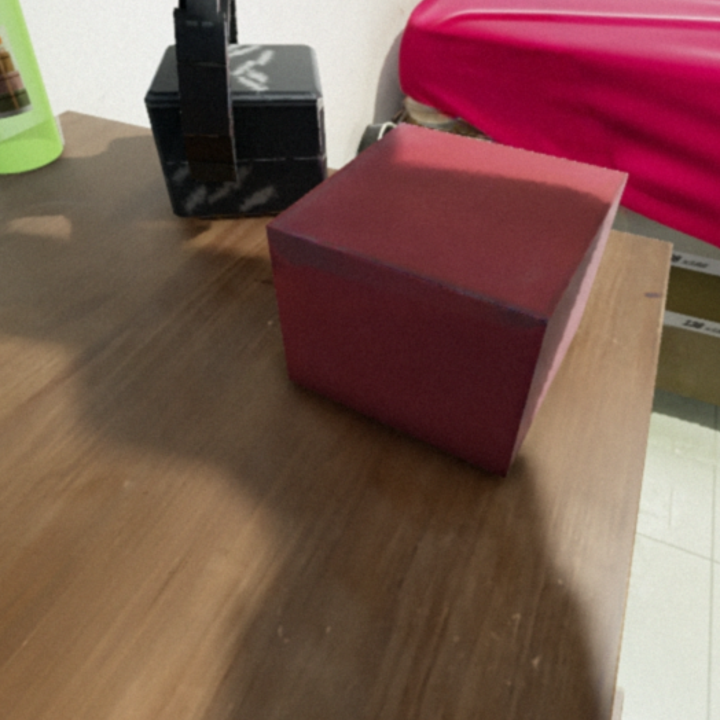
(1) What depth does the camera see the surface at <606, 206> at?
Solution: 8.8 in, roughly.
(2) What depth does the camera see the surface at <691, 0> at?
Solution: 42.0 in, roughly.
(3) What depth does the camera see the red box seen at <467, 246> at?
Solution: 8.1 in, roughly.
